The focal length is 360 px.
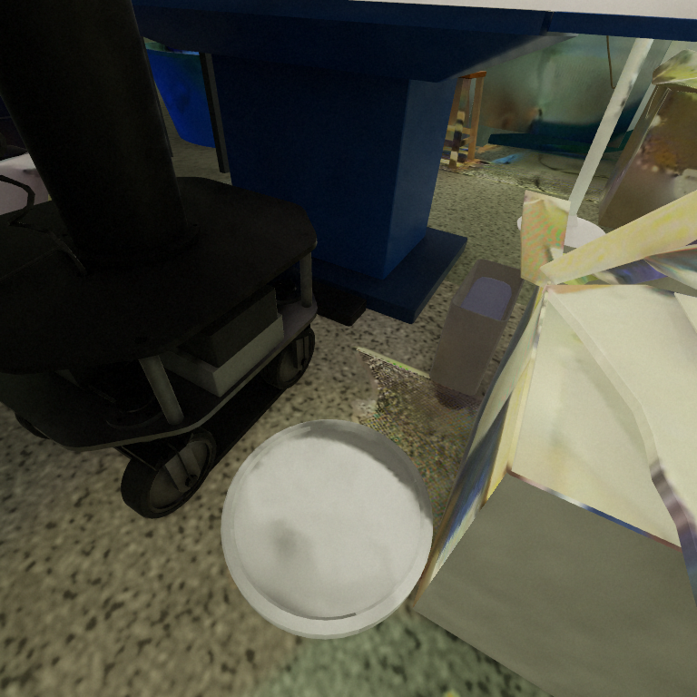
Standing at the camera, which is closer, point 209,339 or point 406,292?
point 209,339

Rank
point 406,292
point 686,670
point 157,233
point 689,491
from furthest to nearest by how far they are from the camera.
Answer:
point 406,292 → point 157,233 → point 686,670 → point 689,491

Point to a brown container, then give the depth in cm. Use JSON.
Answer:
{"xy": [477, 331], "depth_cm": 76.3}

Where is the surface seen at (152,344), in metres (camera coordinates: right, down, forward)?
(-0.208, -0.004, 0.383)

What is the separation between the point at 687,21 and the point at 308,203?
882 mm

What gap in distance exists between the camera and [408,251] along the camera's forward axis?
4.262ft

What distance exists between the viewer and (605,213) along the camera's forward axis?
1.676 metres

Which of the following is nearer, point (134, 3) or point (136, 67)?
point (136, 67)

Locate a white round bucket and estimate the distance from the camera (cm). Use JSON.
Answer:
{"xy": [342, 505], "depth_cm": 49.2}

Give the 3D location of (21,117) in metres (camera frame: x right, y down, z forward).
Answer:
(-0.350, -0.247, 0.386)

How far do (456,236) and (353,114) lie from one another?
0.680 m

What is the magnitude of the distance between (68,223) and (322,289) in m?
0.715

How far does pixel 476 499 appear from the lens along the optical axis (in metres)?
0.360

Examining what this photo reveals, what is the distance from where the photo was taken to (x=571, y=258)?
18.08 inches

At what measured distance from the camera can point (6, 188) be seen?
774 mm

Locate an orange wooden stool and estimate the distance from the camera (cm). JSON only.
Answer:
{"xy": [459, 123], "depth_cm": 213.1}

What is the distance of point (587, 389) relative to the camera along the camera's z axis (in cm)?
42.8

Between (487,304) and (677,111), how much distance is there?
4.485 feet

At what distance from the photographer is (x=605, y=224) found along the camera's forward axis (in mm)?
1700

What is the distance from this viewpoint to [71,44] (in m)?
0.351
